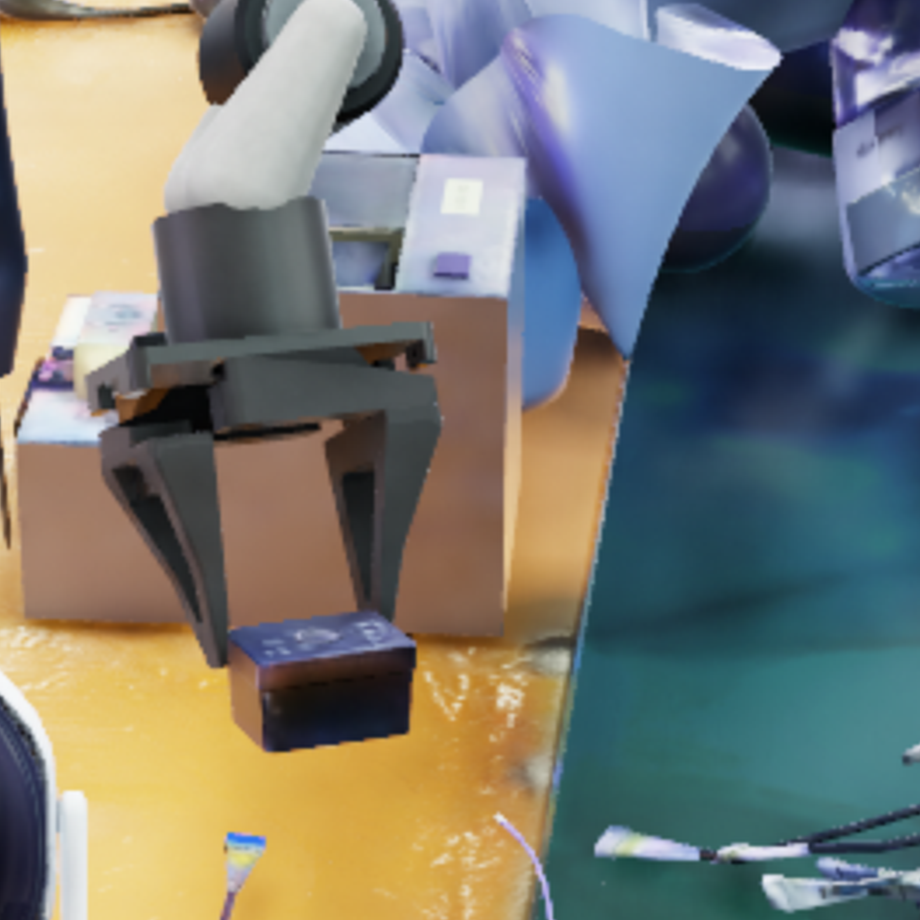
How wide is the black module near [358, 666], so I know how far to open the claw? 5.9 centimeters
